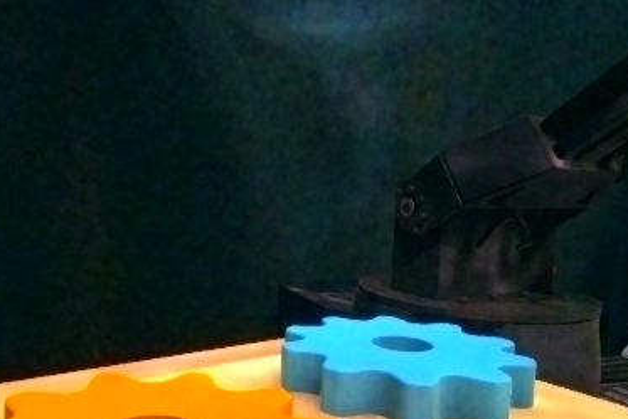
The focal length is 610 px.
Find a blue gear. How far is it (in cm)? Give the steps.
Pixel: (475, 391)
Endpoints: (281, 359), (533, 390)
Apparent size = sqrt((533 - 281)^2 + (390 - 359)^2) = 254 px
Physical size: about 5.0 cm
Distance from the camera = focal length * physical size / apparent size = 610 * 5.0 / 254 = 12.0 cm
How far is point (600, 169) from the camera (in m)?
0.279
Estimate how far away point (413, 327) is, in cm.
14.9
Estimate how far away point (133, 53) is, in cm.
42.2
